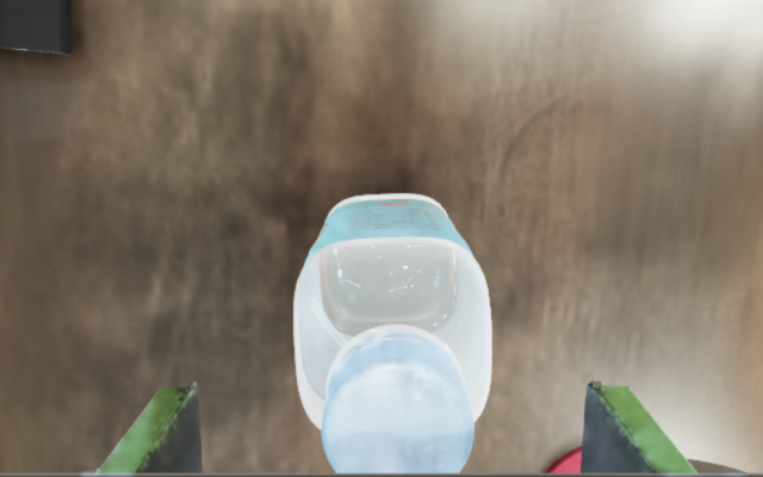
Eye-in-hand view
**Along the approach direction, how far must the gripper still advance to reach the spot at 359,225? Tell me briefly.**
The spot at 359,225: 7.4 centimetres.

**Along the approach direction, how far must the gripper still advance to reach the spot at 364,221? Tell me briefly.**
The spot at 364,221: 8.3 centimetres.

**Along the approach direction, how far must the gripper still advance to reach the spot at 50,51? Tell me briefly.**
The spot at 50,51: 15.3 centimetres.

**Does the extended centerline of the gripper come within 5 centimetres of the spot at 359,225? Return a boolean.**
true

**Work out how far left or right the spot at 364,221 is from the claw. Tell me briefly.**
For the spot at 364,221: 0.8 centimetres to the left.

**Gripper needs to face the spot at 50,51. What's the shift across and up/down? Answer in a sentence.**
Shift it 14.1 centimetres to the left and 8.8 centimetres up.

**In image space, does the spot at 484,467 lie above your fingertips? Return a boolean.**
False.

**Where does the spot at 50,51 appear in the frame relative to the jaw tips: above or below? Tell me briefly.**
In the frame, the spot at 50,51 is above the jaw tips.

